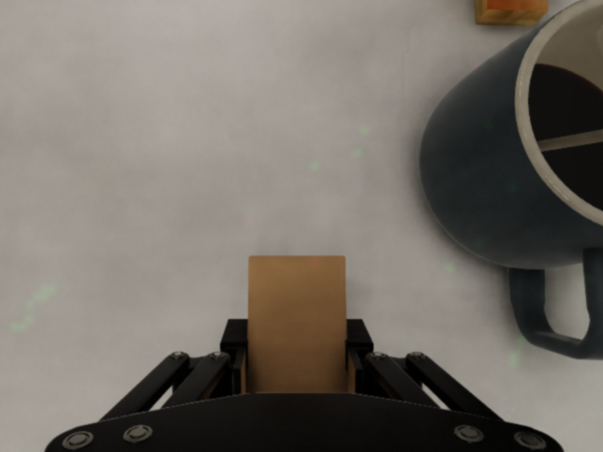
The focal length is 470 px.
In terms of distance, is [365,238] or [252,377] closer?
[252,377]

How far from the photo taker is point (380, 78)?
0.744 feet

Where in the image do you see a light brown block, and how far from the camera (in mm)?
(283, 300), 137 mm

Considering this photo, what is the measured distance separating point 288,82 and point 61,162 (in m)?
0.115

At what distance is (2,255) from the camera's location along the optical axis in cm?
21.1

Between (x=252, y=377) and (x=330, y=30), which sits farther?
(x=330, y=30)

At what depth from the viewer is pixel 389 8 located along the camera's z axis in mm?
231

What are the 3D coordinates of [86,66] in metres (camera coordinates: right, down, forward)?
(-0.105, -0.078, 0.222)

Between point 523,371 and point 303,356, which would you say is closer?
point 303,356

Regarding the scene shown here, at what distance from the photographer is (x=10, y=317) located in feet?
0.684

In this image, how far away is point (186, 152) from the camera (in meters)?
0.219

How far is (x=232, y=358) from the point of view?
0.429 ft

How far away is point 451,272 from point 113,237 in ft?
0.516

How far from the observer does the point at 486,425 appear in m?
0.090

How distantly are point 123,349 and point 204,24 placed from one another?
0.524ft

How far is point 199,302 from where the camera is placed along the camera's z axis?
0.212 m

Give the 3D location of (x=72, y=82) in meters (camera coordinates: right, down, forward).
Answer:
(-0.112, -0.070, 0.221)

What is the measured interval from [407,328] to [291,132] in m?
0.105
